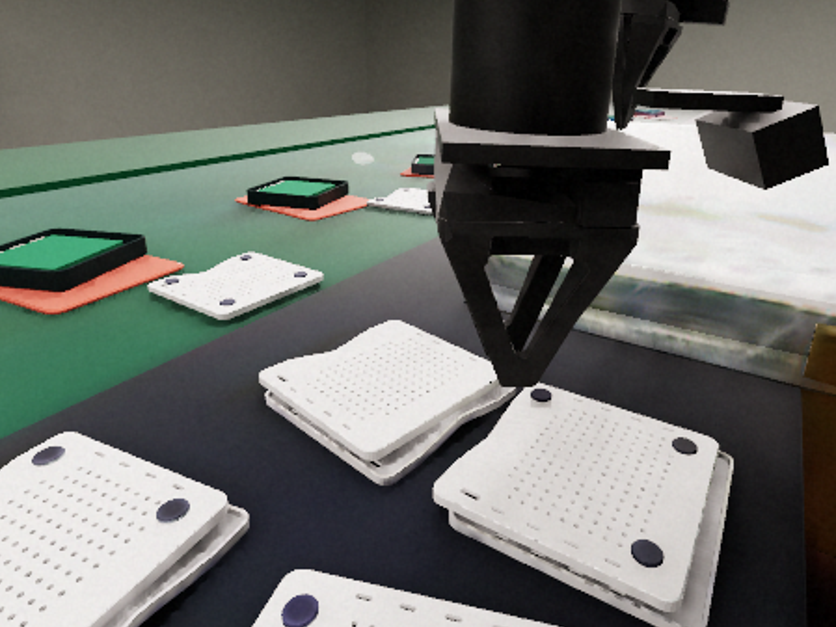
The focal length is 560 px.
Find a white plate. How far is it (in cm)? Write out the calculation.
Position in the image: (535, 462)
Endpoints: (491, 433), (699, 530)
Span in the image = √((699 - 491)² + (530 - 433)²) = 230 px
Real span ≈ 10.0 cm
Distance from the camera = focal length · real span / span in the image = 560 · 10.0 / 230 = 24.3 cm
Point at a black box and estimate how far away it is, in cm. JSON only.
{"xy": [69, 270], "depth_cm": 45.4}
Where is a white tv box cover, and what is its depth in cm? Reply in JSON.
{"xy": [404, 393], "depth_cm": 30.0}
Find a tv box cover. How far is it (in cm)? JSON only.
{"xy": [209, 551], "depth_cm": 21.2}
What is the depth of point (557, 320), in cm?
20.6
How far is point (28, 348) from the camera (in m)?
0.378
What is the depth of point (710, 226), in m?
0.415
